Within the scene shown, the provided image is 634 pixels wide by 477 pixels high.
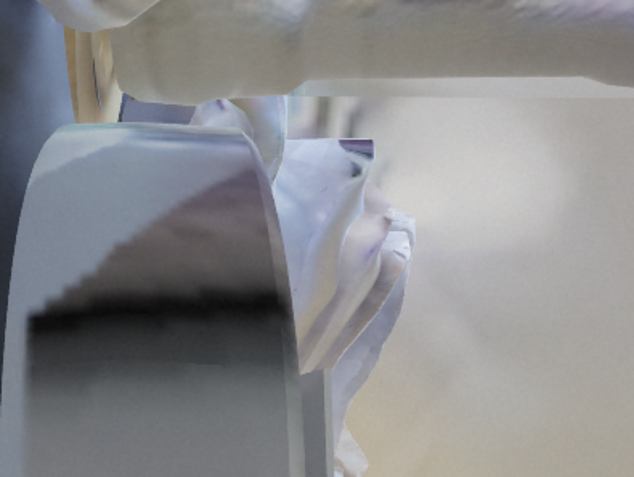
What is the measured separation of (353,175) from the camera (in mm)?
757

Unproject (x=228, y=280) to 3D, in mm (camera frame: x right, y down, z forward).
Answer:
(-9, 4, 100)

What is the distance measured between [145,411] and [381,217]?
0.716 meters

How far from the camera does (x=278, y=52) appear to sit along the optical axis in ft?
0.783

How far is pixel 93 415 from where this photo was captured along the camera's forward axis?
0.093 metres

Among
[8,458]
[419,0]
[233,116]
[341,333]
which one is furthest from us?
[341,333]

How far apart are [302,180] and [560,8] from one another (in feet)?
1.741

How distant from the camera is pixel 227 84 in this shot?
0.249 m

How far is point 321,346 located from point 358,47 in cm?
60.7

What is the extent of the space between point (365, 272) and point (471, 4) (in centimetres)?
58.3

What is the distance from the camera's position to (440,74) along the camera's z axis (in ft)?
0.854

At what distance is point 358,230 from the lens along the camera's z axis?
2.655 ft

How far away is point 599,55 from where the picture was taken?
0.252m

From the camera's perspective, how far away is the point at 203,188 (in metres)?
0.109

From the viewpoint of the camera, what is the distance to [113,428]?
0.092 m

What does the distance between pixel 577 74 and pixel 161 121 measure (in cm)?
13.0

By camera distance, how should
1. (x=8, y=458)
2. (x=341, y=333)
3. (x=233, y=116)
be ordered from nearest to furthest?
(x=8, y=458) → (x=233, y=116) → (x=341, y=333)

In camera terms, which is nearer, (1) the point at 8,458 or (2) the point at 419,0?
(1) the point at 8,458

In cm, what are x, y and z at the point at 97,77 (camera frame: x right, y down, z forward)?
(-5.3, -3.8, 24.3)

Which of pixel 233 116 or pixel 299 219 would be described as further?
pixel 299 219

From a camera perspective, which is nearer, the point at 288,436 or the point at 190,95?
the point at 288,436

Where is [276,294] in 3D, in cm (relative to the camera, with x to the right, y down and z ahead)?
(-0.4, 0.5, 10.0)

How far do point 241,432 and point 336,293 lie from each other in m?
0.726
